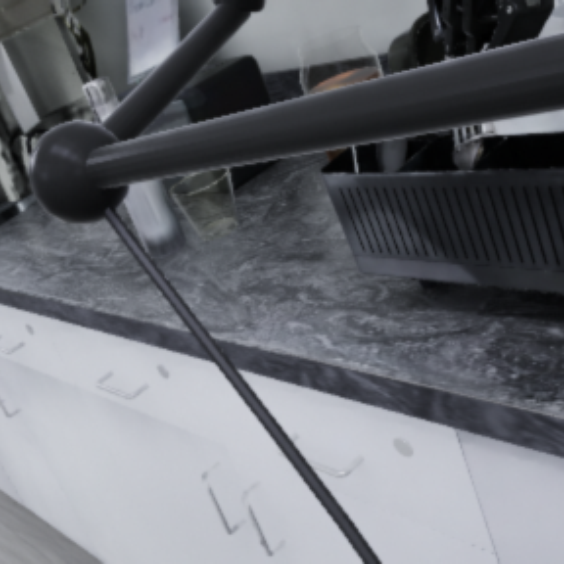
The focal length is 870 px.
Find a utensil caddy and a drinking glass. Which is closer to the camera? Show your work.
Utensil caddy: at (517, 216), depth ~ 65.9 cm
Drinking glass: at (204, 212), depth ~ 119.6 cm
Compare the depths: 65.9 < 119.6
Closer to the camera: utensil caddy
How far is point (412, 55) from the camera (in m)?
0.771
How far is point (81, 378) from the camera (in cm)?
140.8
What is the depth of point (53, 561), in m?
2.190
